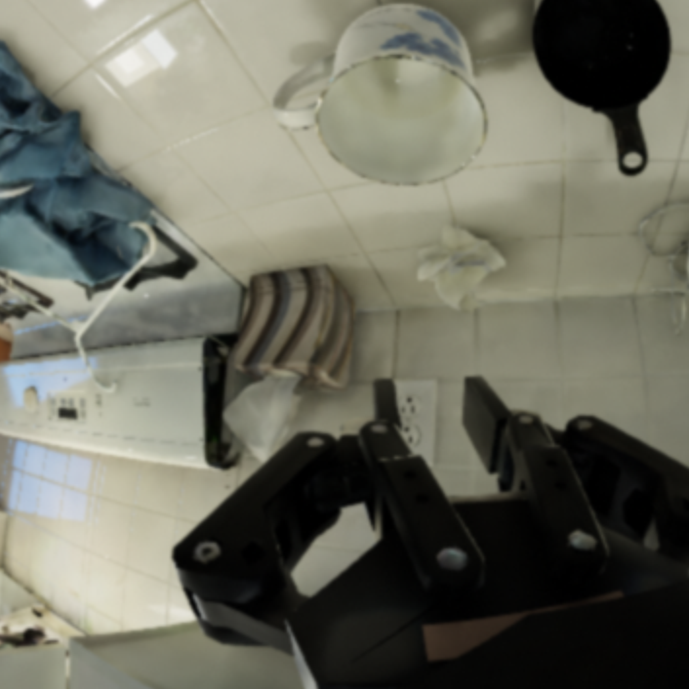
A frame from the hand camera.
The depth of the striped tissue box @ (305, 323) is 50 centimeters.
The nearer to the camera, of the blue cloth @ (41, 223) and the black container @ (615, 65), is the black container.
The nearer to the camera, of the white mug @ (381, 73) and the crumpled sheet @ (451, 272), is the white mug.
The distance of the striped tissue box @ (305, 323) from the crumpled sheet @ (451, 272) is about 18 centimeters.
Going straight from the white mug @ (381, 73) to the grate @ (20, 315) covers 89 centimeters.
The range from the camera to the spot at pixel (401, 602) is 7 centimeters.
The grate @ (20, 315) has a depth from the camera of 76 centimeters.
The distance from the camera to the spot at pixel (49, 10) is 20 centimeters.
